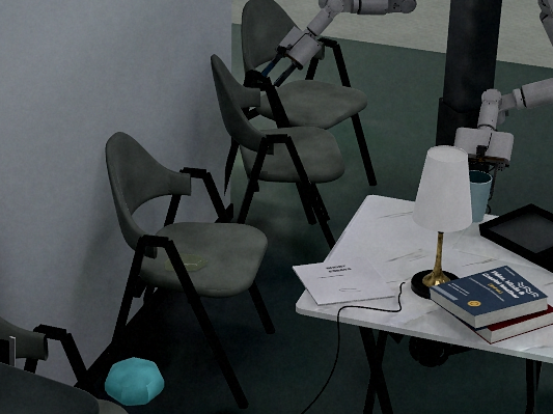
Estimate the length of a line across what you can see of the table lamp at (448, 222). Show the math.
True span: about 14.0 cm
Endpoints: (415, 222), (470, 223)
Span in the image = sqrt((470 - 415)^2 + (223 - 222)^2) = 55 px
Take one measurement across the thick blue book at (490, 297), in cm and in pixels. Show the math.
True span: about 23.5 cm
Endpoints: (446, 310), (534, 286)
Span in the image = sqrt((534 - 446)^2 + (310 - 286)^2) = 91 px
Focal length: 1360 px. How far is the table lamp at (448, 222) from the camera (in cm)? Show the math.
Depth = focal length * true span / span in the image = 1360 * 14.0 / 55 = 346.2 cm
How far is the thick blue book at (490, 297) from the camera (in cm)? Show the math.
Depth = focal length * true span / span in the image = 1360 * 23.5 / 91 = 351.2 cm
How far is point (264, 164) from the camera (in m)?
4.93
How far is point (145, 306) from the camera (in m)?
4.71
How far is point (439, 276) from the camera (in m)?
3.53
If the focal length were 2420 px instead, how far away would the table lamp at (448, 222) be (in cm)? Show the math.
Depth = focal length * true span / span in the image = 2420 * 14.0 / 55 = 616.0 cm
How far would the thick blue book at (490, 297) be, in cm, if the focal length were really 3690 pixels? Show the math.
Depth = focal length * true span / span in the image = 3690 * 23.5 / 91 = 952.9 cm
